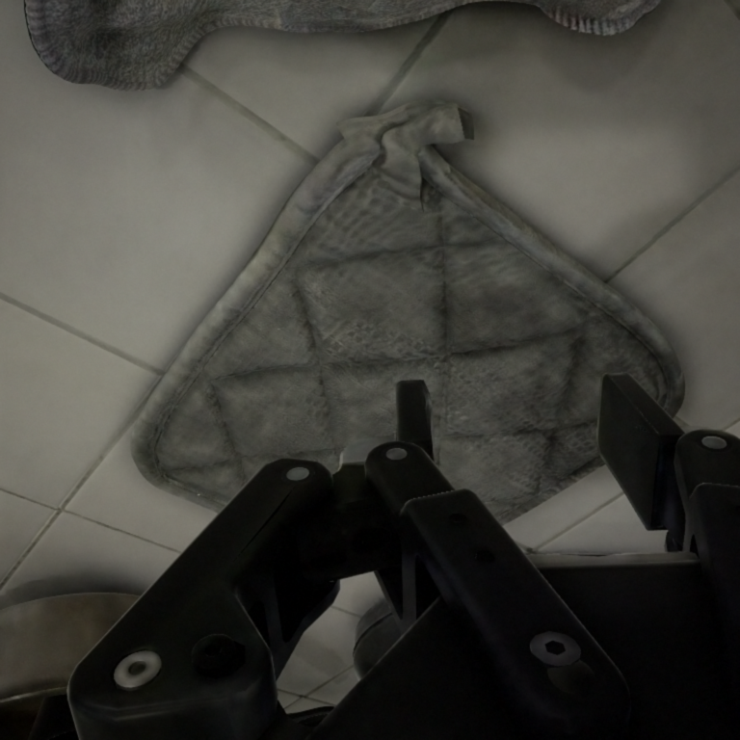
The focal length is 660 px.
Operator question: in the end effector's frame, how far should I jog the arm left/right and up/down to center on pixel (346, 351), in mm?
It's 47 mm left and 15 mm down in the gripper's frame.
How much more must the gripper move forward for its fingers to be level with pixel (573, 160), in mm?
That'd be 75 mm.
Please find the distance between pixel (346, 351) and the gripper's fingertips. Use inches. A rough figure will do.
That's about 4 in.
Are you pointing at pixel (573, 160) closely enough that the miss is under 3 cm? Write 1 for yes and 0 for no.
0
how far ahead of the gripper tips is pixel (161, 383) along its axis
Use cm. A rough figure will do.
Something like 9 cm.
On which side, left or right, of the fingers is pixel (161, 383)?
Left, judging by the image.
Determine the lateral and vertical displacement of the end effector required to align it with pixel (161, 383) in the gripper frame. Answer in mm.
Go 122 mm left and 31 mm down.
